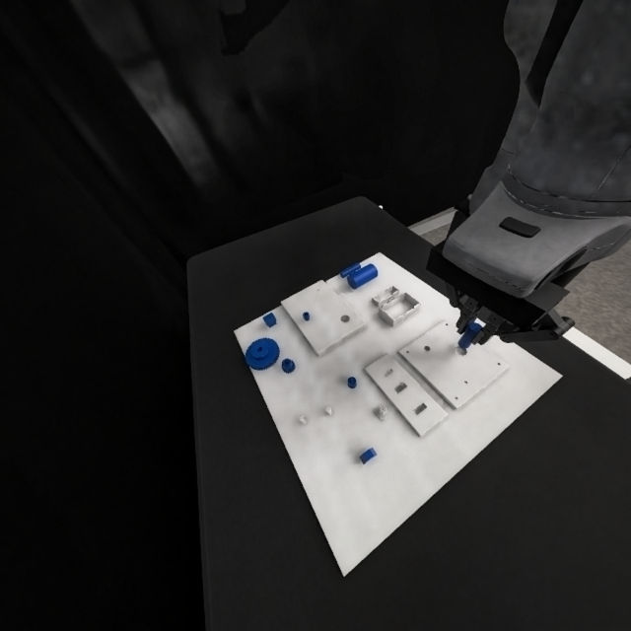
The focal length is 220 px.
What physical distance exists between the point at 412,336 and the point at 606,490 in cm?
26.2

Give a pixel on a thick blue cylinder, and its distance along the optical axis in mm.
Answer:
(364, 278), 460 mm

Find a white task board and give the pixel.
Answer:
(348,334)

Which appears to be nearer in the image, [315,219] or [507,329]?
[507,329]

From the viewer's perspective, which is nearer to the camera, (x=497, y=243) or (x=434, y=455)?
(x=497, y=243)

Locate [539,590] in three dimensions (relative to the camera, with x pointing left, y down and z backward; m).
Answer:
(-0.215, 0.263, -0.213)

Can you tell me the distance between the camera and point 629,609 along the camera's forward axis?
0.20 meters

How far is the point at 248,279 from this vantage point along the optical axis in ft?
1.84

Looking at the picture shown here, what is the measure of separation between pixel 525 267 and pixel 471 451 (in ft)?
0.84

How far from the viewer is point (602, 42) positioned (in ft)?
0.32

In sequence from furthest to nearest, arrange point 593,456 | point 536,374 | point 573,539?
point 536,374, point 593,456, point 573,539

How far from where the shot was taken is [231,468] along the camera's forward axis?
12.27 inches

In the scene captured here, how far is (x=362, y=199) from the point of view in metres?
0.73

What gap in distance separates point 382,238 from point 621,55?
1.646 ft

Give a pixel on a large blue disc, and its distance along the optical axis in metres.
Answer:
[267, 350], 0.391 metres

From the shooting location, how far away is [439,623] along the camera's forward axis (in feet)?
0.69

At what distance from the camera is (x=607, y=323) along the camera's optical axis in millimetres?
1141

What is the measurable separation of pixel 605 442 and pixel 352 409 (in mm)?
306

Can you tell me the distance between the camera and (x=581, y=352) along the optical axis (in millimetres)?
340

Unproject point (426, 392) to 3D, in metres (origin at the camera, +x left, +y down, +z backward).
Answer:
(-0.161, 0.112, -0.322)
